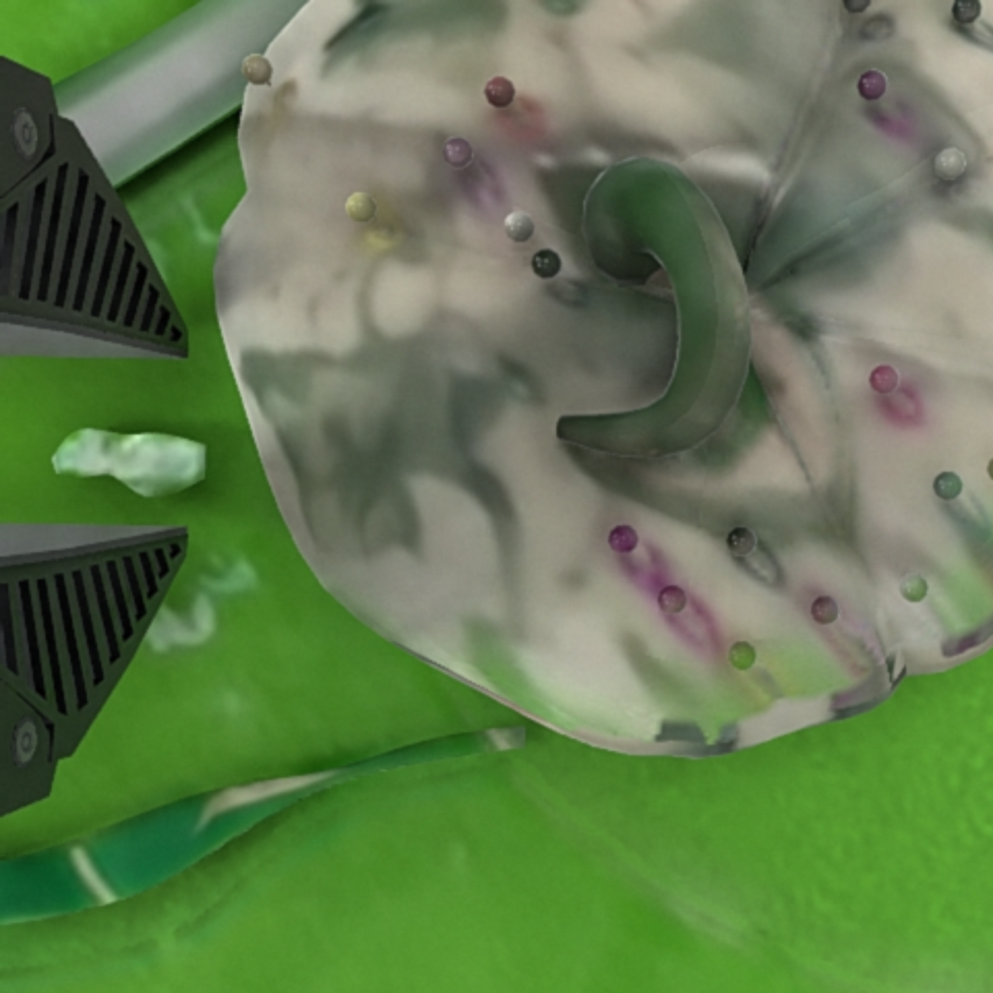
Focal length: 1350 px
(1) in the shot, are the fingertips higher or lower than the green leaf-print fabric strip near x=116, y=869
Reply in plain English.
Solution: The fingertips are higher in the shot.
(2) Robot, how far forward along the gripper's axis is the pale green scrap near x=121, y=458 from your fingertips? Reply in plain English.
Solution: For the fingertips to be even with the pale green scrap near x=121, y=458, the arm must advance 1.2 cm.
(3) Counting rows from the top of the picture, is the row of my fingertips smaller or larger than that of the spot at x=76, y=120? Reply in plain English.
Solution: The row number is larger for the fingertips.
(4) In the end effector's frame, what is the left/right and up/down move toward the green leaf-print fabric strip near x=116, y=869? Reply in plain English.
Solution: In the end effector's frame, pointing the fingers straight at the green leaf-print fabric strip near x=116, y=869 calls for a shift of 0.2 cm left and 6.7 cm down.
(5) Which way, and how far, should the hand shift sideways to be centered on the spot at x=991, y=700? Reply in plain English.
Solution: The lateral shift required before the jaws line up with the spot at x=991, y=700 is 13.8 cm right.
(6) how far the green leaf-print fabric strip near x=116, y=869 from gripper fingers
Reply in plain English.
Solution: From the end effector fingertips to the green leaf-print fabric strip near x=116, y=869 it is 6.8 cm.
